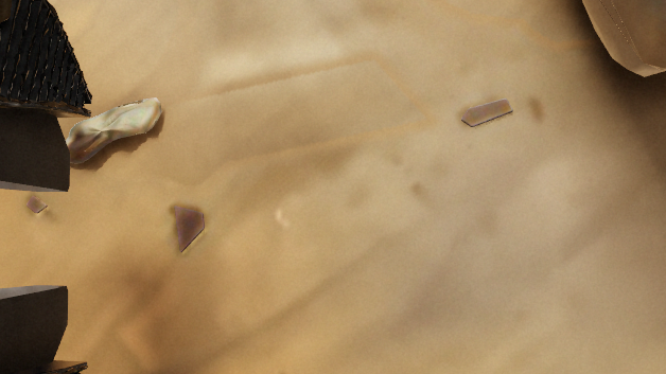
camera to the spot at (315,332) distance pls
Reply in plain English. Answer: 0.220 m, roughly.
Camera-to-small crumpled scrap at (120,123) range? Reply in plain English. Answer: Roughly 0.226 m.
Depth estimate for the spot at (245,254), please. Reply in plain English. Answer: The camera is 0.224 m from the spot at (245,254).
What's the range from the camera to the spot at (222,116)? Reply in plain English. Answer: It's roughly 0.229 m from the lens.
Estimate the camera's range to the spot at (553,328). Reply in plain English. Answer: The spot at (553,328) sits about 0.213 m away.
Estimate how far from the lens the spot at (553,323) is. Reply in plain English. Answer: About 0.213 m from the camera.
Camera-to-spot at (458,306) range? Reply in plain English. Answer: The spot at (458,306) sits about 0.216 m away.
